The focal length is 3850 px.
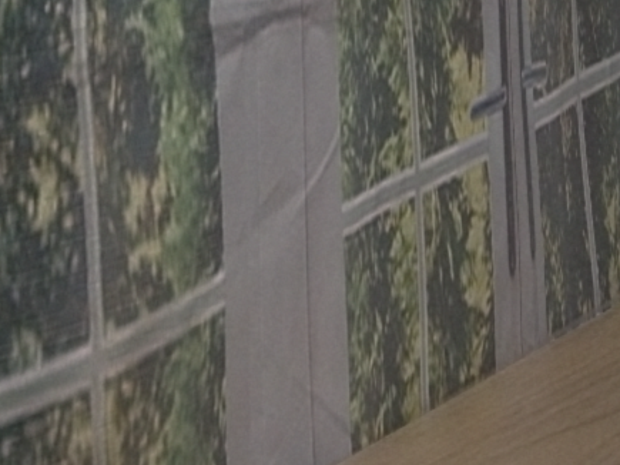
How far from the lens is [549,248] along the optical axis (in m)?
1.77

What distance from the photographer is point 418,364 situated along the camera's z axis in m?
1.54

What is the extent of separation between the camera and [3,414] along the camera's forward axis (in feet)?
3.58

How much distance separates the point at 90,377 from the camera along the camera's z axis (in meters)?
1.15

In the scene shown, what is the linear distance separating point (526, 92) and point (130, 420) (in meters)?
0.58

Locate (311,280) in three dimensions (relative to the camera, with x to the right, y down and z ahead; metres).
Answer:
(0.001, 0.017, 1.386)

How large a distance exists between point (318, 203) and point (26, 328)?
0.30 m

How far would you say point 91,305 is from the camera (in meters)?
1.15

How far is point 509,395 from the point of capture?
5.059 feet

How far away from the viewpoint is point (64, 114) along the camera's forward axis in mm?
1130

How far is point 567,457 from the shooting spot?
1.36 metres

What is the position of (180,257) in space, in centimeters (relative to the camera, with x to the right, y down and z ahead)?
(-4.1, 0.8, 122.9)

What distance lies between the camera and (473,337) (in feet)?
5.33

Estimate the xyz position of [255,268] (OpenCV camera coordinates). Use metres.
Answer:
(-0.019, 0.012, 1.318)
